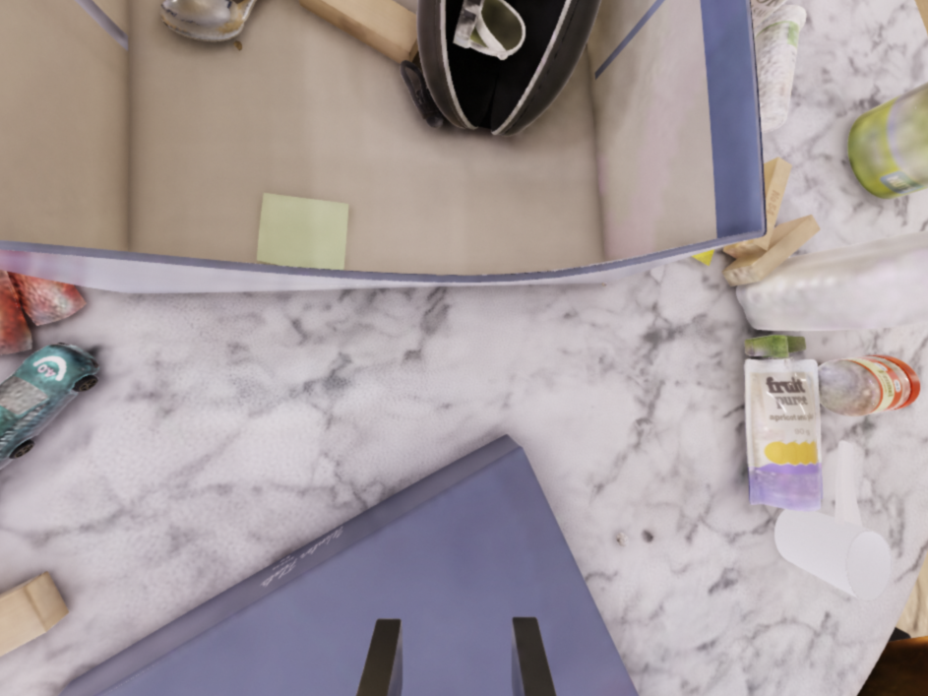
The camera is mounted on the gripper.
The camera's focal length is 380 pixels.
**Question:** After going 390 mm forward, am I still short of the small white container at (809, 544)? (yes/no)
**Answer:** no

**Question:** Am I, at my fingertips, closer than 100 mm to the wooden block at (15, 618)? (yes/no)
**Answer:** no

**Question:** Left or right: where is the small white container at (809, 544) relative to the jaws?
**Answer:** Looks like right.

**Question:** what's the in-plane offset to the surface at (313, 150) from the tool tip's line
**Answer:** Go 92 mm to the left and 194 mm up.

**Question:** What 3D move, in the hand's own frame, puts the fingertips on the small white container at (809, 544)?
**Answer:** Using the gripper's own axes, the move from the fingertips to the small white container at (809, 544) is 252 mm to the right, 76 mm down and 161 mm forward.

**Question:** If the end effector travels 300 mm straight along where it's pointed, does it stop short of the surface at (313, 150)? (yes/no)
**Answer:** no

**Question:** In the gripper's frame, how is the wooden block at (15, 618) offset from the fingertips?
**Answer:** Measured from the fingertips in the tool frame, the wooden block at (15, 618) lies 216 mm to the left, 54 mm down and 72 mm forward.

